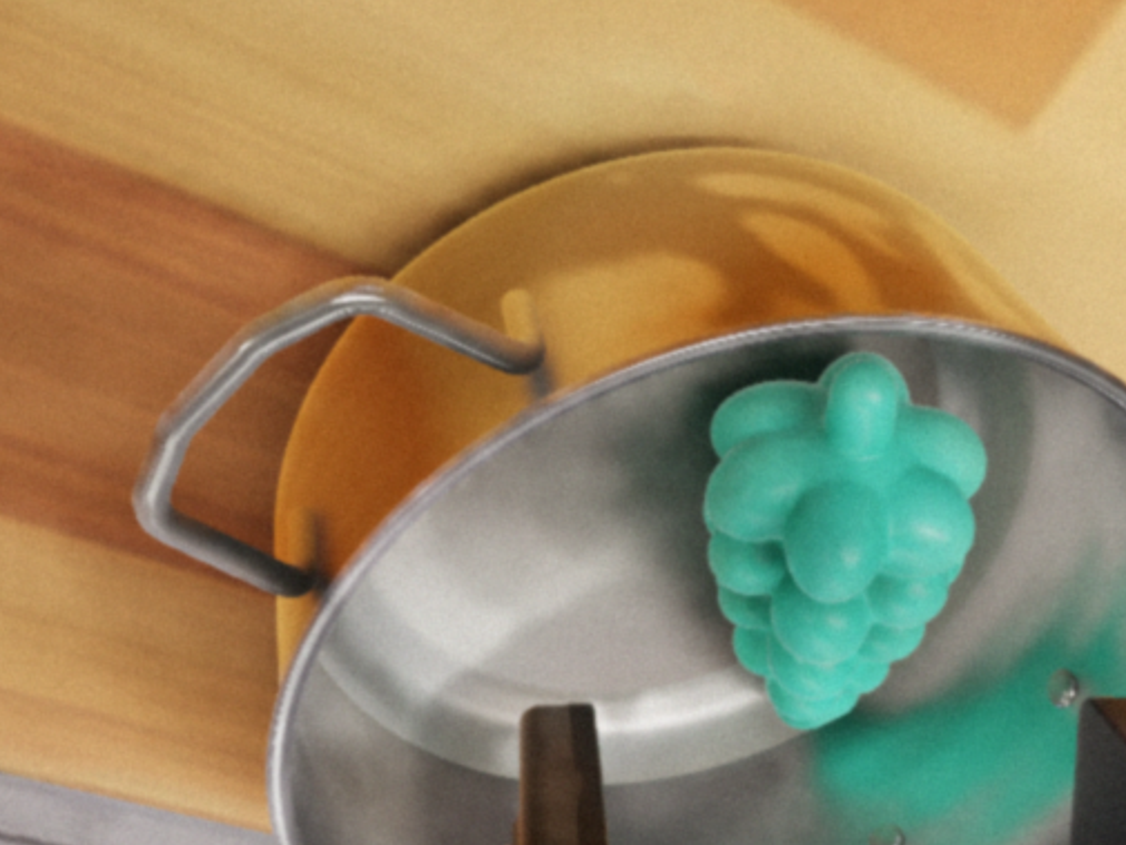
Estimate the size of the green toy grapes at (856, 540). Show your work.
True size ≈ 4.5 cm
Edge pixels: (803, 381), (896, 659)
Size in the image = √((896 − 803)² + (659 − 381)²) = 293 px
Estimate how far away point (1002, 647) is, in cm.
26.8
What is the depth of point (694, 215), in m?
0.204
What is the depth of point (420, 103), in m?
0.220
